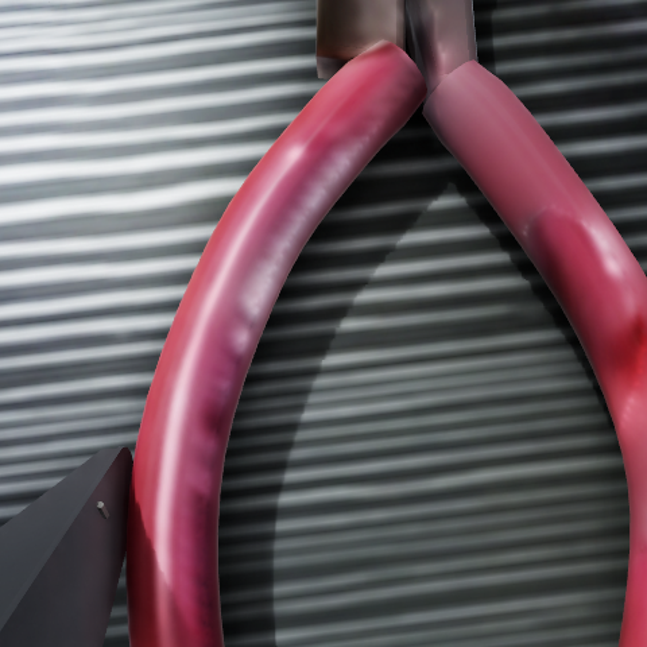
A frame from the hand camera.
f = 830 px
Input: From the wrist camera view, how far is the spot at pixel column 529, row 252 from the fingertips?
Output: 2.1 centimeters
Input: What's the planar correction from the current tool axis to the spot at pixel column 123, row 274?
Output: left: 2.8 centimeters, then up: 1.3 centimeters
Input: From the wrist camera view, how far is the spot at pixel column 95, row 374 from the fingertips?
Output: 3.2 centimeters
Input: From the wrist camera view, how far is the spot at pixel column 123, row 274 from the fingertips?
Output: 3.4 centimeters
